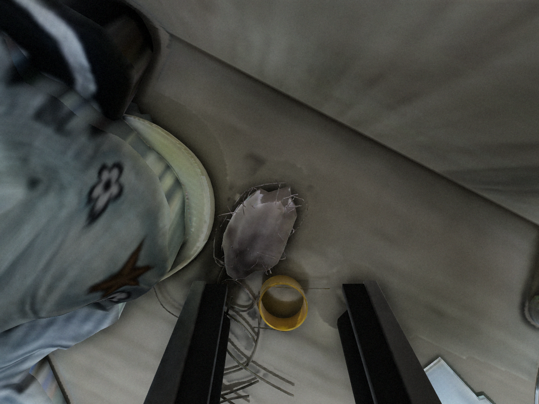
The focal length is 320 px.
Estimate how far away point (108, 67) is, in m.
0.098
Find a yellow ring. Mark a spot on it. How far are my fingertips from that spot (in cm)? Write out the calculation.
Where the fingertips would meet: pixel (284, 302), depth ≈ 11.6 cm
Yellow ring: pixel (278, 325), depth ≈ 11.9 cm
Forward = object depth − fingertip depth = 11.9 − 11.6 = 0.3 cm
Right of the fingertips ≈ -0.2 cm
Down from the fingertips ≈ 1.0 cm
Total distance = √(forward² + right² + down²) = √(0.3² + (-0.2)² + 1.0²) = 1.1 cm
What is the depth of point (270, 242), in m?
0.112
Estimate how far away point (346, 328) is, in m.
0.112
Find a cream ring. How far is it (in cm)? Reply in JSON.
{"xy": [173, 148], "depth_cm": 11.1}
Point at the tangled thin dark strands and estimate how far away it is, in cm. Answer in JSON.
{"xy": [228, 307], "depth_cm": 12.3}
